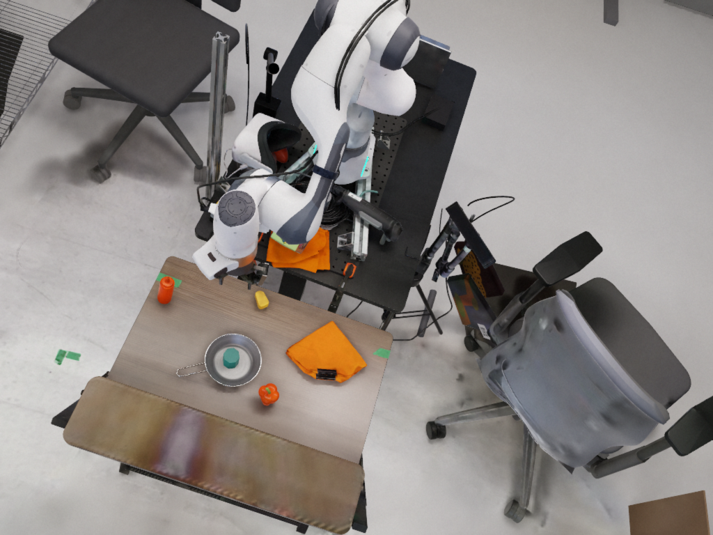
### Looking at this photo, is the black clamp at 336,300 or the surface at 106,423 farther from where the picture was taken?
The black clamp at 336,300

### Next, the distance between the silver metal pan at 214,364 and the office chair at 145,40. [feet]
4.3 ft

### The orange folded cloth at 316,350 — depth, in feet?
5.8 ft

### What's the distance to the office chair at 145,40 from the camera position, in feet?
7.9 ft

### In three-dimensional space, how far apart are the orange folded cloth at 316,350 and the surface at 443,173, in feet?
2.4 ft

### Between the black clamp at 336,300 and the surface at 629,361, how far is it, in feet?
3.2 ft

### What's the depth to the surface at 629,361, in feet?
7.1 ft

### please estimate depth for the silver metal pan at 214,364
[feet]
5.6 ft

